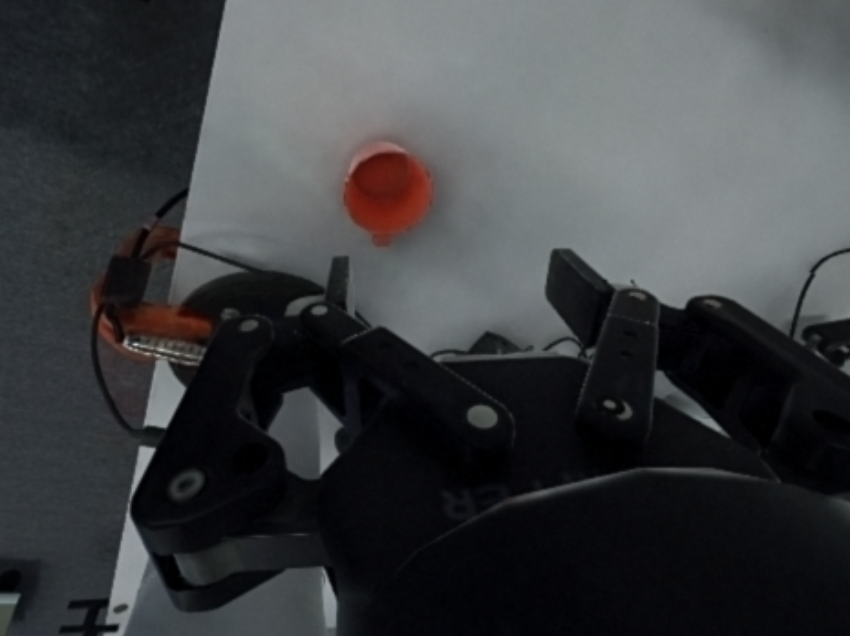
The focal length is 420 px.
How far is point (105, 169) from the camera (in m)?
0.96
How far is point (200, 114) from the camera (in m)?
0.93
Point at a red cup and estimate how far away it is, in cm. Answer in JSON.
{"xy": [403, 196], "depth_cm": 30.7}
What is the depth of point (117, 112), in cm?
89.7
